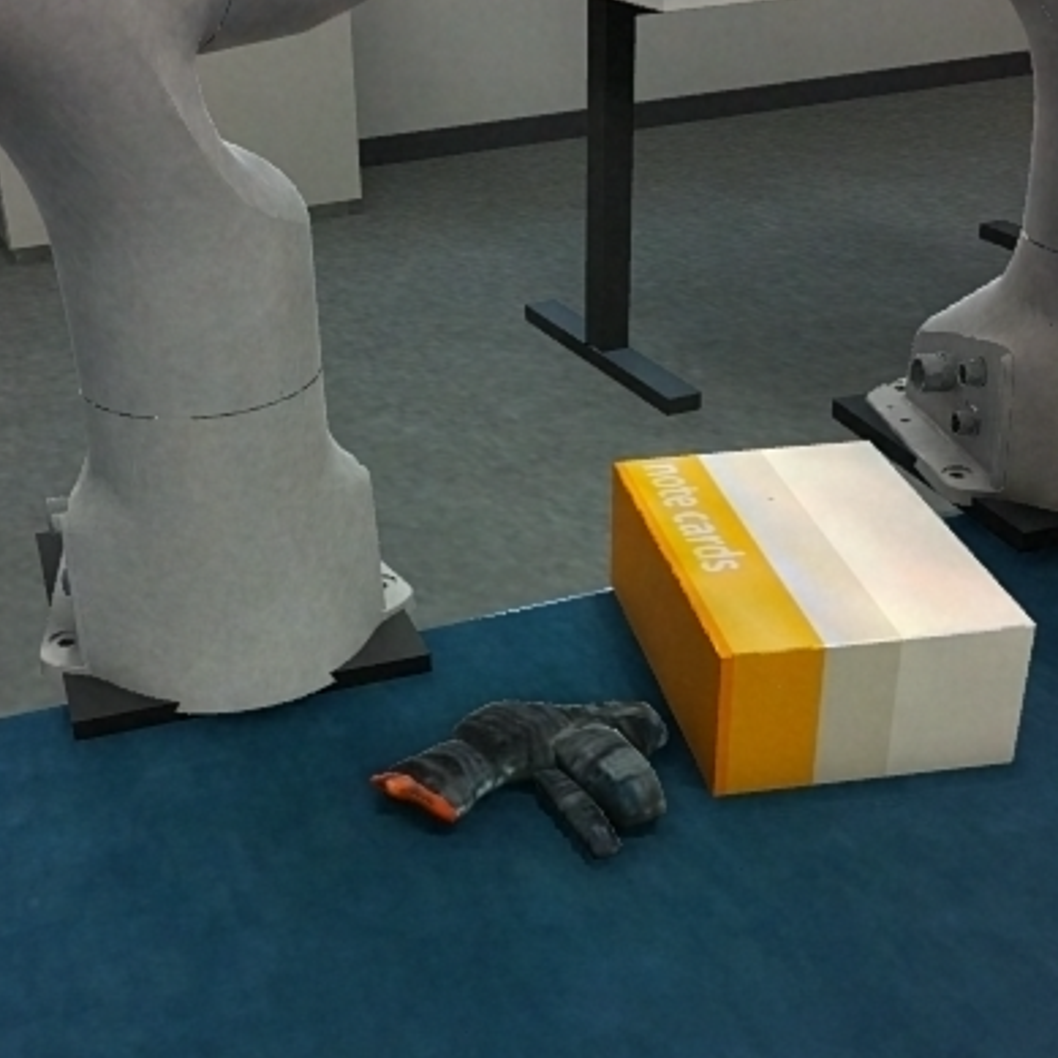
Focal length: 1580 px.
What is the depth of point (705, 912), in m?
0.608
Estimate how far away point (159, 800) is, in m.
0.681
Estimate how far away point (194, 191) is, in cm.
62.5
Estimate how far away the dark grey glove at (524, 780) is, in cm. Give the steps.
Real size ≈ 12.0 cm
Edge pixels: (369, 780), (657, 780)
Apparent size = 657 - 369 = 288 px
Depth = focal length × real size / apparent size = 1580 × 12.0 / 288 = 65.8 cm
